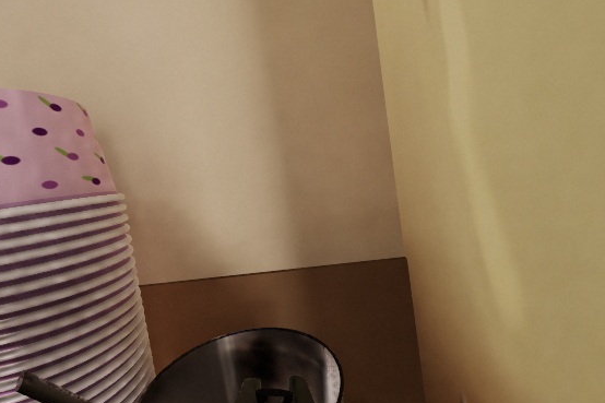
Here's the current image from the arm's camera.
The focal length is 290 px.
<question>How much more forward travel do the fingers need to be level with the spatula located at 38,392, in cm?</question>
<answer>0.5</answer>
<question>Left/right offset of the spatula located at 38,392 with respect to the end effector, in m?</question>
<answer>0.080 to the left</answer>
